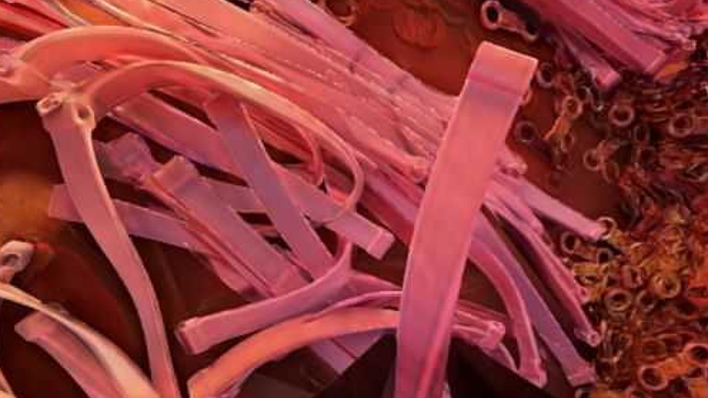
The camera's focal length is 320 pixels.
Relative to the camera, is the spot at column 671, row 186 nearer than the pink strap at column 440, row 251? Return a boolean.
false
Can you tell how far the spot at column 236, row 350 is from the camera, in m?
The camera is 0.170 m from the spot at column 236, row 350.
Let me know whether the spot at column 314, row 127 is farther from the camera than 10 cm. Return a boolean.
true
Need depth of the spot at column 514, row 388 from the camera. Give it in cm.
I'd estimate 5.9 cm.
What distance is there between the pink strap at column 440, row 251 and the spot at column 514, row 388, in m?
Looks like 0.041 m.
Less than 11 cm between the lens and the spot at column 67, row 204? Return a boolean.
false
